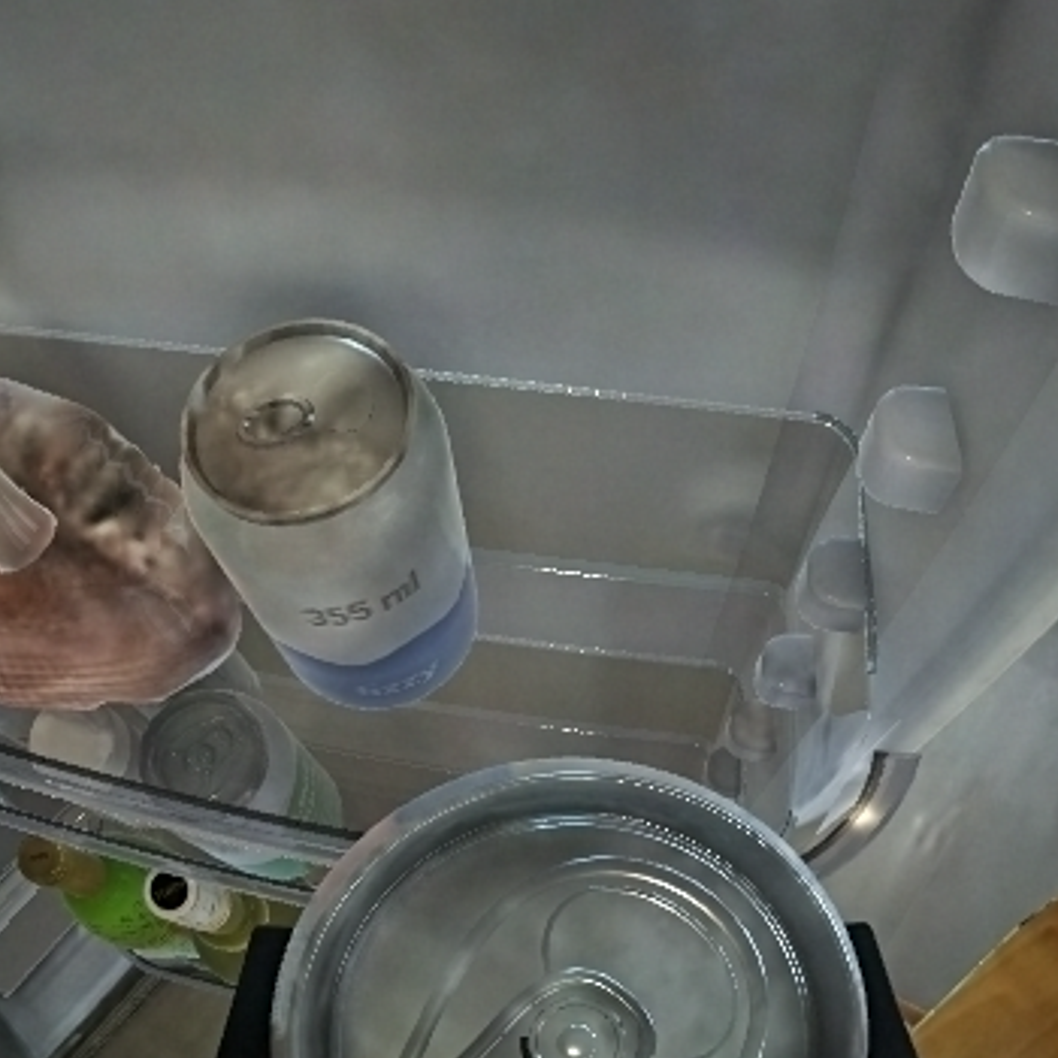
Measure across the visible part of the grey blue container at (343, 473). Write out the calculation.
Real span: about 6.2 cm
Opposite edges: (232, 584), (449, 439)
Apparent span = sqrt((449 - 232)^2 + (584 - 439)^2) = 261 px
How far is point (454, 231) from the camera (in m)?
0.22
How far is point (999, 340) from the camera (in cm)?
15.5
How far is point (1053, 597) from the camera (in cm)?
14.0
